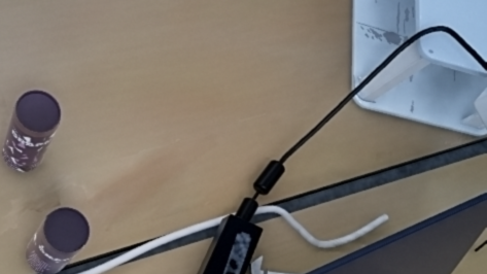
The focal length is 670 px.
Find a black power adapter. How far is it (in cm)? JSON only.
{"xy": [222, 261], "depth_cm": 82.3}
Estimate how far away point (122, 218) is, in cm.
83.0
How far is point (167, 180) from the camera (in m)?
0.861
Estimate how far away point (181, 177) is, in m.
0.868
